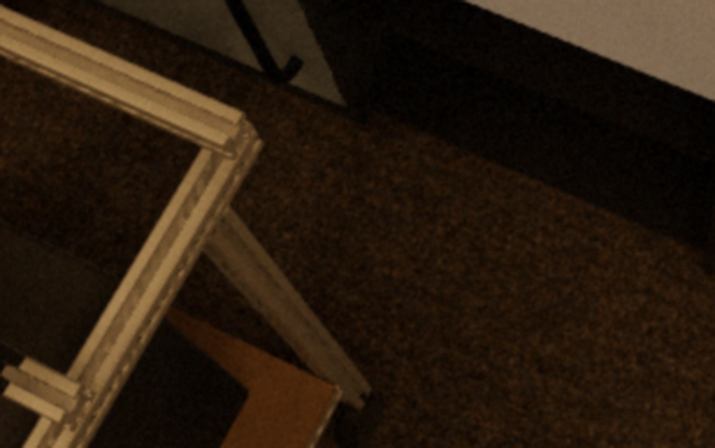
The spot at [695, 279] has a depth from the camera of 1127 mm.
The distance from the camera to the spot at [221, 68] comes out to 1272 mm.
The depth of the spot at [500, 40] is 1013 mm.
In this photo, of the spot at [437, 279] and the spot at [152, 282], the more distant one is the spot at [437, 279].
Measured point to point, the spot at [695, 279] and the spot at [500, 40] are 276 mm apart.
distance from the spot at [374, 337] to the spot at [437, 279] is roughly 71 mm
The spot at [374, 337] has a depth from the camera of 1161 mm.
